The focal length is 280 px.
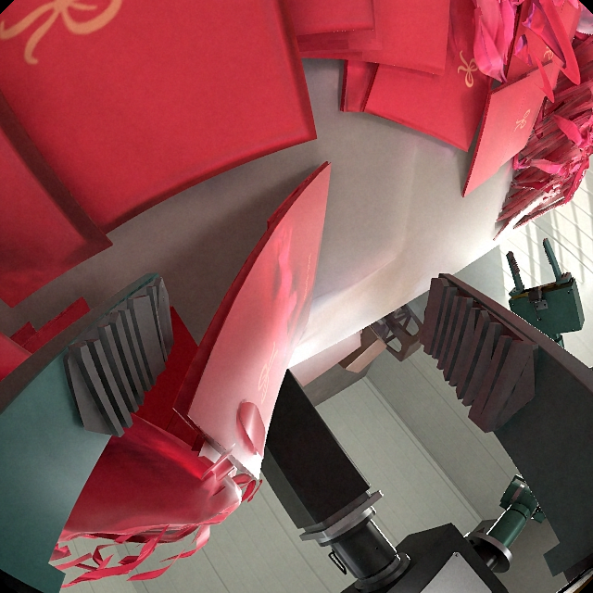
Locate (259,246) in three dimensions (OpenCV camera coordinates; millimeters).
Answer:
(-13, -18, 99)

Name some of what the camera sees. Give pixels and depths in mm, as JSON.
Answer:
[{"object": "gift bag", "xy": [243, 321], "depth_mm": 90}]

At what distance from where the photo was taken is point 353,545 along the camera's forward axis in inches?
14.53

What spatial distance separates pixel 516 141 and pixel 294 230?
1.018 ft

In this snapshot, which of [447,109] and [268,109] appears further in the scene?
[447,109]

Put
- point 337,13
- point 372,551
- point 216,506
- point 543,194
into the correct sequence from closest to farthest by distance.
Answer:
point 337,13 → point 216,506 → point 543,194 → point 372,551

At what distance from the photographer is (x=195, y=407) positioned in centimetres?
6.2

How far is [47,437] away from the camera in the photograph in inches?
1.14

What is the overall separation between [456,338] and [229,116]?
0.270 feet

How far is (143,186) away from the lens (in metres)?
0.07

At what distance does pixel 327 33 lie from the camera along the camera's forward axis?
6.3cm

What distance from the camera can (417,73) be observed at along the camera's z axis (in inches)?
4.81

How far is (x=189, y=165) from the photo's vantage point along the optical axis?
0.07m

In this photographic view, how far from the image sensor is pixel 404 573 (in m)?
0.31

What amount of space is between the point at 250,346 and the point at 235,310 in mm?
25

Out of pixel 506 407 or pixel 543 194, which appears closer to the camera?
pixel 506 407

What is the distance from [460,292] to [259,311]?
0.07 meters

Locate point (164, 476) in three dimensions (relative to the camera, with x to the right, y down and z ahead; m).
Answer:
(-0.039, 0.053, 0.065)
